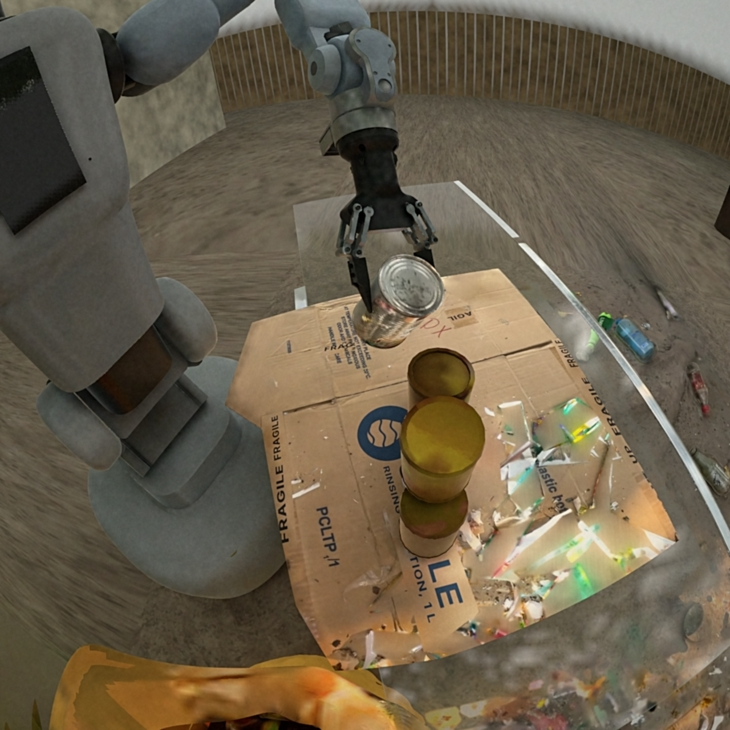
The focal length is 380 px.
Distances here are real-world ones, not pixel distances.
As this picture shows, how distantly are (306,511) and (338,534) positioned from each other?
0.05 m

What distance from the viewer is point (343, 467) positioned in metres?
0.50

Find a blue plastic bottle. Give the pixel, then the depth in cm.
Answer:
[645,349], 110.5 cm

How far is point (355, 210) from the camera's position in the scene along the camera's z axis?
36.4cm

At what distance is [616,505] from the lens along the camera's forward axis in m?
0.41

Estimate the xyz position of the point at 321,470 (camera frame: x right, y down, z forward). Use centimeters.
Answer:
(-5.9, 14.4, 50.1)

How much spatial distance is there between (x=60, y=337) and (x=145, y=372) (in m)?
0.15

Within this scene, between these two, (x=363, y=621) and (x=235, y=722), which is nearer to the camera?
(x=363, y=621)

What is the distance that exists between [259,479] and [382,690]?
0.45m

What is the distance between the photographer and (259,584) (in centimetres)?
71.7

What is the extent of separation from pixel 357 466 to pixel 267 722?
19.13 inches

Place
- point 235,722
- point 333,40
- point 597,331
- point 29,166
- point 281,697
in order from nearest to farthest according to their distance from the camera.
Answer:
point 29,166 → point 281,697 → point 333,40 → point 235,722 → point 597,331

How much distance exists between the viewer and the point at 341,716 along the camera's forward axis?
23.1 cm

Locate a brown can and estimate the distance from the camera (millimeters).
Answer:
[444, 424], 300 millimeters

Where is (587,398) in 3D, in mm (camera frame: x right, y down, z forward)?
(354, 53, 531)

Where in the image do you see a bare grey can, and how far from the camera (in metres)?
(402, 309), 0.374 metres

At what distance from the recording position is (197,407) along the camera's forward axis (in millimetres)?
689

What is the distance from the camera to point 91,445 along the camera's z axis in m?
0.37

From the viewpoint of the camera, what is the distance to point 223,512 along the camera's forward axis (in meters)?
0.65
